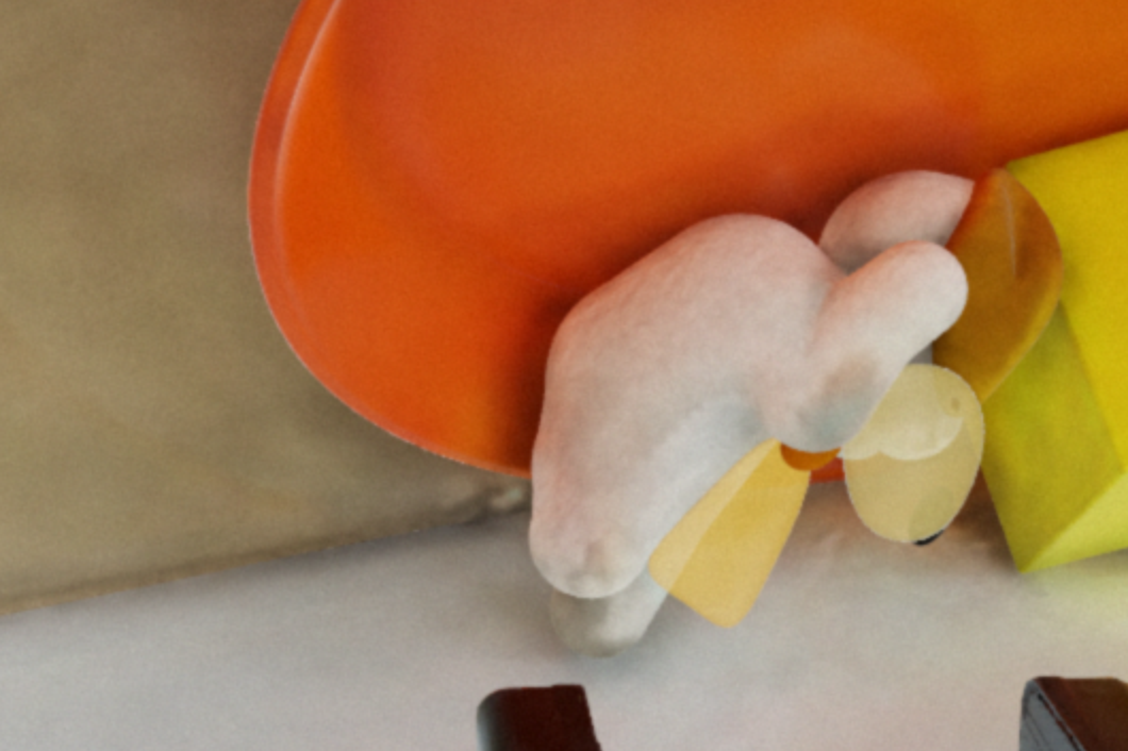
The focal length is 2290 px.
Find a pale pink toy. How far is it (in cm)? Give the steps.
Position in the image: (705, 441)
Edge pixels: (532, 470), (1036, 342)
Span in the image = √((1036 - 532)² + (470 - 342)²) = 520 px
Physical span ≈ 5.7 cm
Distance = focal length · physical span / span in the image = 2290 · 5.7 / 520 = 25.1 cm
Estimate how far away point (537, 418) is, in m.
0.27
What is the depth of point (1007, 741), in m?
0.25
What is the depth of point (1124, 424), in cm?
25.1
